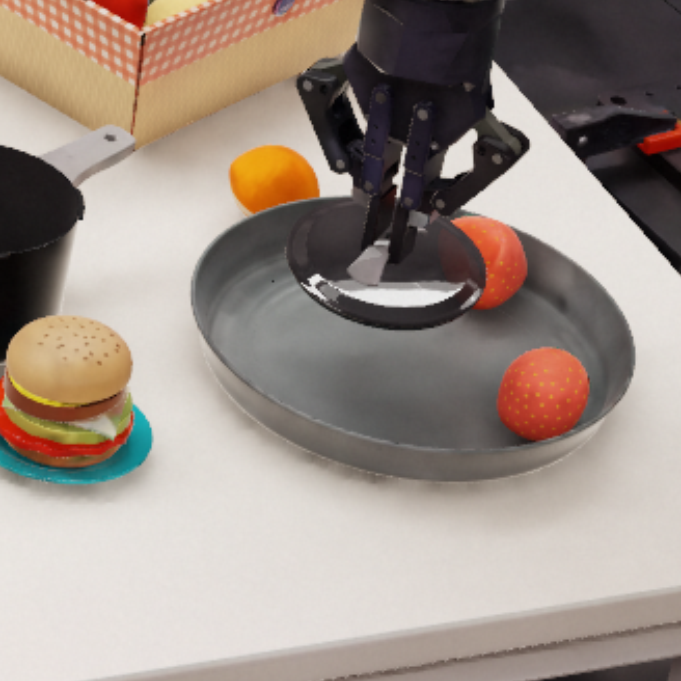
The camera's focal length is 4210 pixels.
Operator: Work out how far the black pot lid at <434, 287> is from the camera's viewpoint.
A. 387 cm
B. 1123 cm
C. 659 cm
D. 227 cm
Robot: D.
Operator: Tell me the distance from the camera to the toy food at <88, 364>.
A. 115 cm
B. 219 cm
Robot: B.
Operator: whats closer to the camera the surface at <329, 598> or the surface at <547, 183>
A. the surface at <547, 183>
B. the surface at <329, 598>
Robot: B.
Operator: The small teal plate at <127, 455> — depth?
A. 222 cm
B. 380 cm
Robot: A.
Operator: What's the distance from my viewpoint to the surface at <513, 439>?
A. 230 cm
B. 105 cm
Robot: A.
